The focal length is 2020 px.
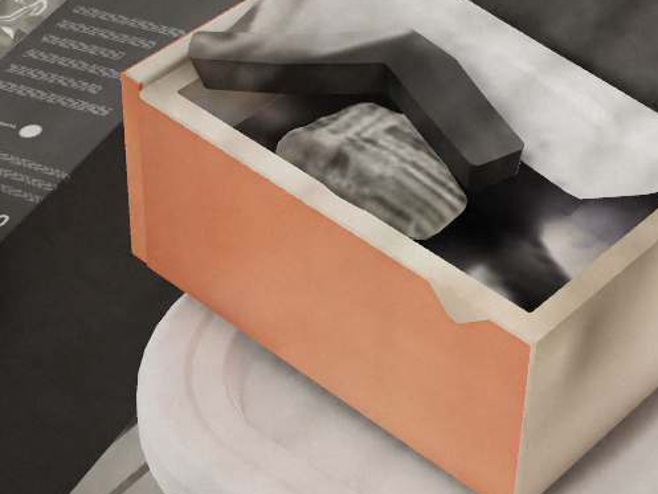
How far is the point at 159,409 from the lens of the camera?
48.5 centimetres

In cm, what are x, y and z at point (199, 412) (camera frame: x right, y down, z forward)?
(-3.1, 3.9, 48.5)

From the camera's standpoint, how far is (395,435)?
1.574ft

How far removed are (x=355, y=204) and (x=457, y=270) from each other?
0.030 meters

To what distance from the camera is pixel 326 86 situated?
0.479m

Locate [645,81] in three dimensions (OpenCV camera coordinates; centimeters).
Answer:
(7.6, -4.0, 47.9)

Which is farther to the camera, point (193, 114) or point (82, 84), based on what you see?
point (82, 84)

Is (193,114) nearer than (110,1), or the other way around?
(193,114)

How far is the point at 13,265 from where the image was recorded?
649 millimetres

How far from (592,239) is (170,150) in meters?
0.103

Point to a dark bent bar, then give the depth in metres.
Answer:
(462, 129), 0.457 metres

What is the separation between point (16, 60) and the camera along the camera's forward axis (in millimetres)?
716

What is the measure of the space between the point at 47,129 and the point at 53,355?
0.076 m

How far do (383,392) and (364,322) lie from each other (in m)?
0.020

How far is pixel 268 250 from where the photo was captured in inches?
18.83

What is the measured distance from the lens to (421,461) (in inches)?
18.94

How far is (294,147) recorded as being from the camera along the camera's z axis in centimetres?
46.8
